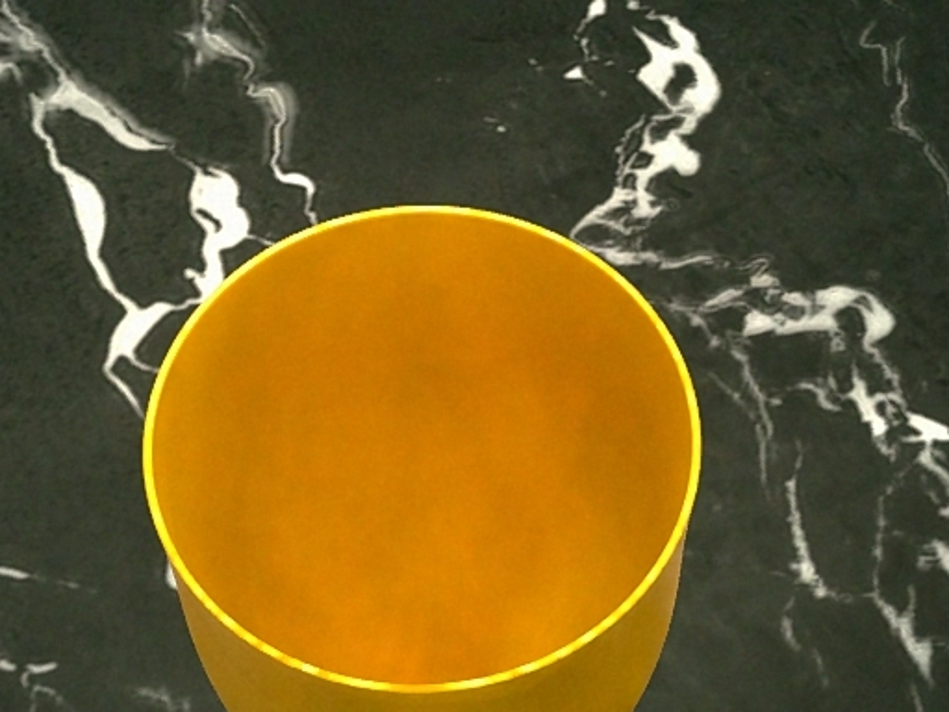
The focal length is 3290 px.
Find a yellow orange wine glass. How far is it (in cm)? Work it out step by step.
Position in the image: (518, 429)
Opposite edges: (143, 458), (700, 458)
Size in pixels = 700 − 143 = 557 px
Real size ≈ 8.5 cm
Distance = focal length × real size ÷ size in pixels = 3290 × 8.5 ÷ 557 = 50.2 cm
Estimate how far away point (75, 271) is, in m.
0.705
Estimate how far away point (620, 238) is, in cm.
70.7
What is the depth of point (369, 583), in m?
0.575
